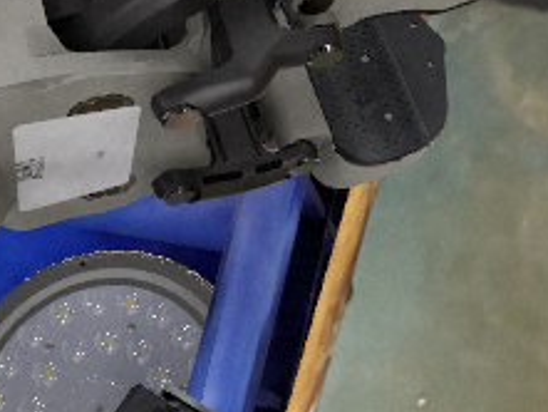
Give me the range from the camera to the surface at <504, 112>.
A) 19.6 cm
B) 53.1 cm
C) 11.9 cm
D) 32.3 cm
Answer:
D
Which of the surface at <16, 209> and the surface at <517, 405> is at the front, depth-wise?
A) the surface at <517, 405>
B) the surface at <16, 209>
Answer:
B
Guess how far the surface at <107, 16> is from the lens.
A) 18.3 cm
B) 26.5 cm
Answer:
A
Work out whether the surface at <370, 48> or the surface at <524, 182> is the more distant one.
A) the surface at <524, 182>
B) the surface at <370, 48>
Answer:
A
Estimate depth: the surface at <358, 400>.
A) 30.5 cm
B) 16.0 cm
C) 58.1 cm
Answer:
A
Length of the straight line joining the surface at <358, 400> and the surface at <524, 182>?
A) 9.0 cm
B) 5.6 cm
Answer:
A
